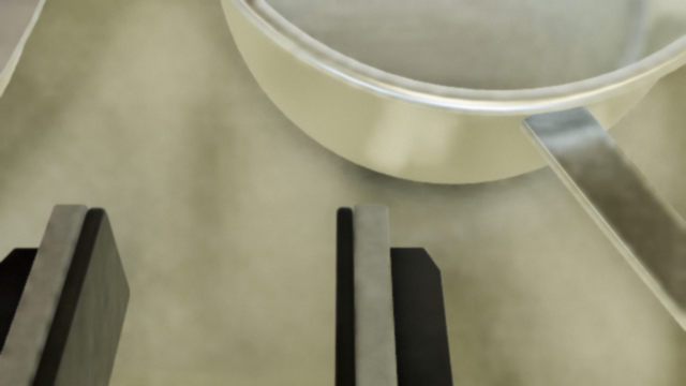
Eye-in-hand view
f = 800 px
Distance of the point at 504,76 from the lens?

around 24.8 centimetres

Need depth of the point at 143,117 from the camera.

around 24.7 centimetres

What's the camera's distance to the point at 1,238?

around 23.6 centimetres

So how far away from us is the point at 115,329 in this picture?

around 12.0 centimetres

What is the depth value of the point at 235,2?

around 17.0 centimetres

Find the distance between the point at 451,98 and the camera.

around 16.2 centimetres

